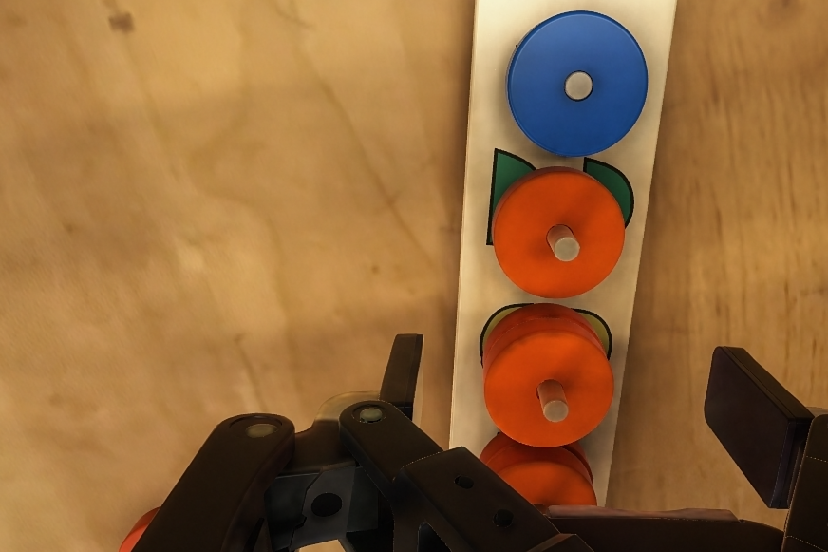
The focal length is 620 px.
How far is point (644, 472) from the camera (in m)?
0.221
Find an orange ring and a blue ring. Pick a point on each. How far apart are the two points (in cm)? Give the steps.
Orange ring: at (522, 347), depth ≈ 16.9 cm
Blue ring: at (617, 58), depth ≈ 15.9 cm
Gap across the image ≈ 7.9 cm
Depth gap = 16.9 − 15.9 = 1.0 cm
Straight-line distance = √(gap across the image² + depth gap²) = √(7.9² + 1.0²) = 8.0 cm
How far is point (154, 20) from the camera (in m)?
0.172
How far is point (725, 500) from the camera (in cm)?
22.6
